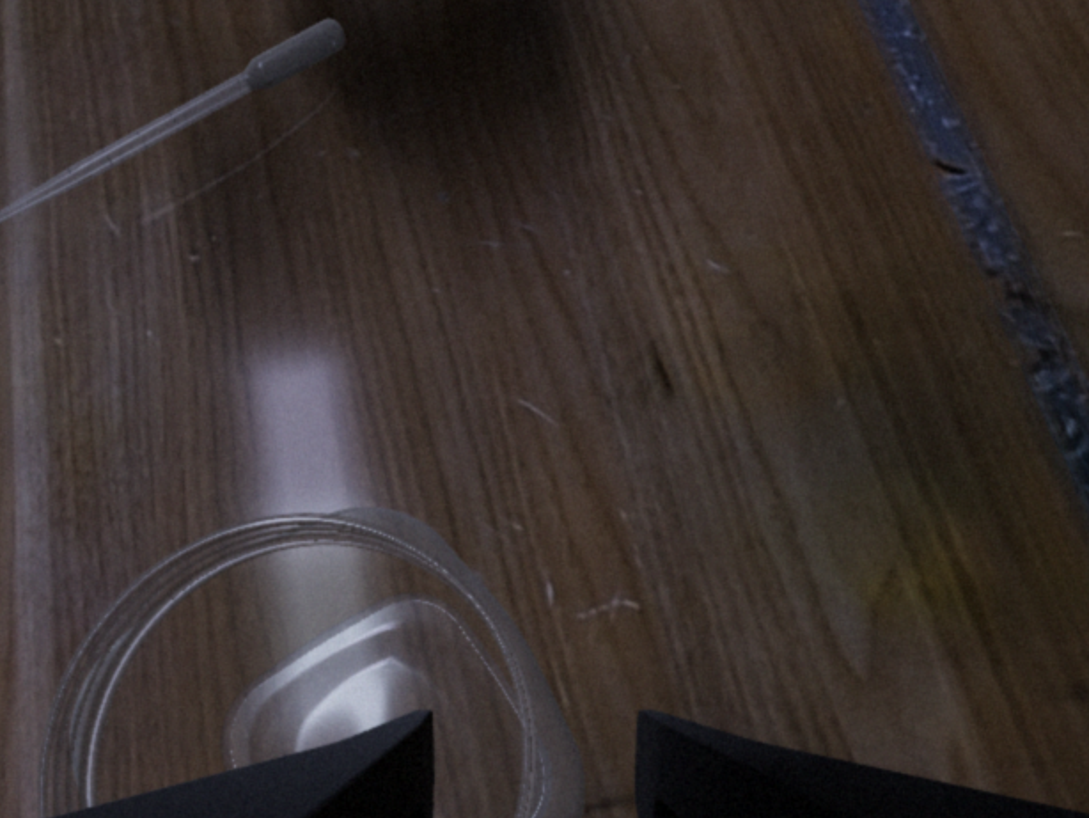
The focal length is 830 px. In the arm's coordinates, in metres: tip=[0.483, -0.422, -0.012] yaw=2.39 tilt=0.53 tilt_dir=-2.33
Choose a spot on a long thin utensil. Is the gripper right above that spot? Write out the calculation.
Long thin utensil: at (300, 55)
Spot straight below the gripper: (531, 752)
Error right in the picture ≈ -0.082 m
Error up in the picture ≈ 0.261 m
Picture right, in the arm's axes = (cos(yaw), sin(yaw)) = (cos(2.39), sin(2.39)) = (-0.731, 0.683)
Picture up, in the arm's axes = (-sin(yaw), cos(yaw)) = (-0.683, -0.731)
Move = error right × picture right + error up × picture up = -0.082 × (-0.731, 0.683) + 0.261 × (-0.683, -0.731) = (-0.118, -0.247) m
New position = tip + move = (0.483, -0.422) + (-0.118, -0.247) = (0.365, -0.669) m
Distance to move = √((-0.118)² + (-0.247)²) = 0.274 m
Lined up (within 0.02 m)? 0.274 ≥ 0.02, so no
